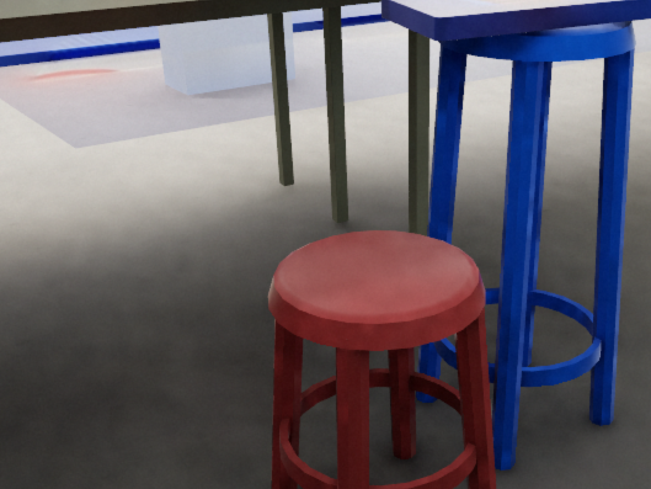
Measure the straight-line distance from pixel (620, 52) to the blue stool seen at (593, 41).
[A] 2.7 cm
[B] 1.3 cm
[C] 5.5 cm
[D] 11.3 cm
C
Compute the depth of the red stool seen at (443, 297) in camera coordinates.
[A] 191.6 cm
[B] 644.4 cm
[C] 104.5 cm
[D] 351.4 cm
C
Distance of the blue stool seen at (593, 41) from the lens?
[A] 114.1 cm
[B] 63.1 cm
A
